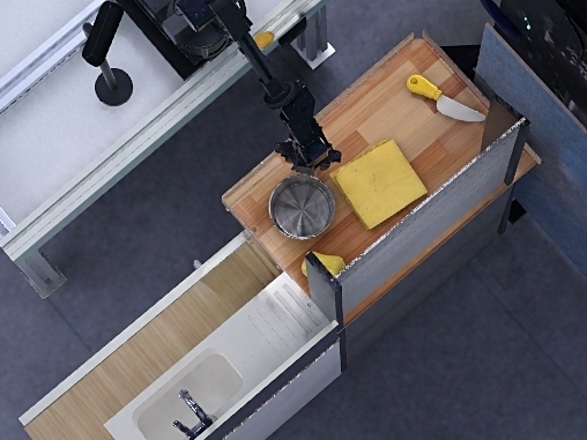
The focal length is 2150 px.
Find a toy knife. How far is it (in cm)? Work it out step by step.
Location: (472, 114)
Edge pixels: (408, 80), (476, 122)
Size in pixels = √((476 - 408)² + (122 - 80)²) = 80 px
Actual size ≈ 12.3 cm
Depth = focal length × actual size / size in pixels = 2150 × 12.3 / 80 = 330.6 cm
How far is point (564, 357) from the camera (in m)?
3.718
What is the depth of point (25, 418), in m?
3.302
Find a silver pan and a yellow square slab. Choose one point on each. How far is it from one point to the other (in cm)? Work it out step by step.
Silver pan: pixel (288, 207), depth ≈ 327.3 cm
Yellow square slab: pixel (383, 195), depth ≈ 326.2 cm
Difference in the image plane ≈ 14.5 cm
Depth difference = 327.3 - 326.2 = 1.1 cm
Distance = √(difference in the image plane² + depth difference²) = √(14.5² + 1.1²) = 14.5 cm
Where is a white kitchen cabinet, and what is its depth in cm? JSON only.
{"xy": [101, 358], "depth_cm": 331.6}
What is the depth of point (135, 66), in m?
3.387
